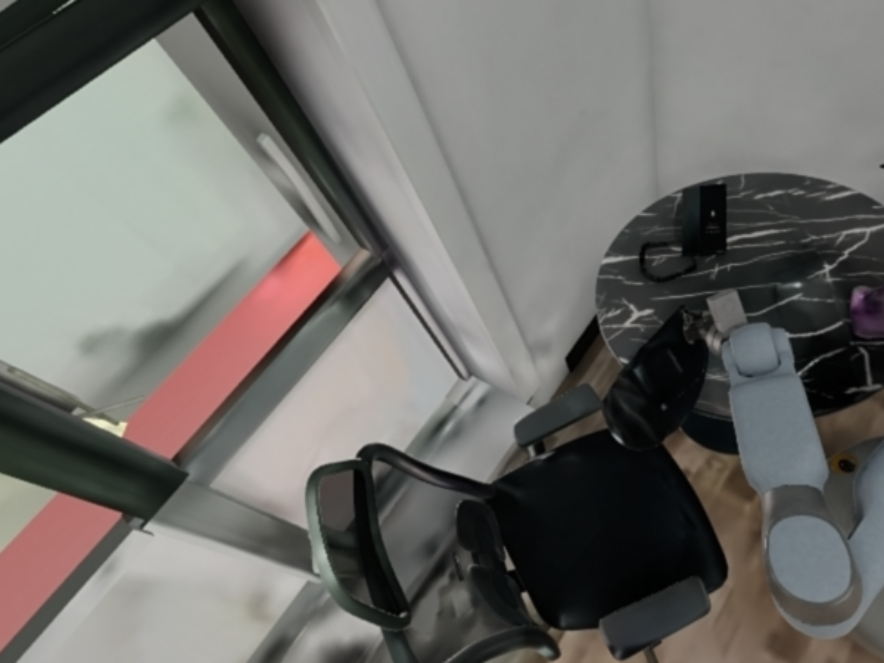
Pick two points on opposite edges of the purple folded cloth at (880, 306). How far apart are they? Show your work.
Actual span ≈ 12.8 cm
Endpoints: (880, 285), (880, 337)
Apparent span = 337 - 285 = 52 px
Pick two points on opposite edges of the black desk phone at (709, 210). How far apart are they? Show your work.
Actual span ≈ 20.1 cm
Endpoints: (709, 184), (709, 255)
Apparent span = 255 - 184 = 71 px
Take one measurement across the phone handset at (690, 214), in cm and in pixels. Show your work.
Actual span ≈ 19.0 cm
Endpoints: (690, 188), (690, 254)
Apparent span = 254 - 188 = 66 px
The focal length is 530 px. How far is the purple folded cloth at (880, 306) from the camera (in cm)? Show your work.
Depth = focal length * actual span / apparent span = 530 * 12.8 / 52 = 130.5 cm
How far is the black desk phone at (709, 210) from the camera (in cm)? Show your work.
Depth = focal length * actual span / apparent span = 530 * 20.1 / 71 = 150.0 cm
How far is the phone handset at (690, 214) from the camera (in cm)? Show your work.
Depth = focal length * actual span / apparent span = 530 * 19.0 / 66 = 152.6 cm
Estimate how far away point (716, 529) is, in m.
1.77
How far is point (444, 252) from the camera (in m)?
1.35
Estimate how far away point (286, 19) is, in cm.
95.0
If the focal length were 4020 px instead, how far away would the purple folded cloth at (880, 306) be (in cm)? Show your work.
Depth = focal length * actual span / apparent span = 4020 * 12.8 / 52 = 989.5 cm
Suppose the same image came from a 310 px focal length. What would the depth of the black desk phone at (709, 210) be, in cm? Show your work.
Depth = focal length * actual span / apparent span = 310 * 20.1 / 71 = 87.8 cm
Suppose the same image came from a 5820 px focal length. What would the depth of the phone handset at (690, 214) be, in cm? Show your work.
Depth = focal length * actual span / apparent span = 5820 * 19.0 / 66 = 1675.5 cm
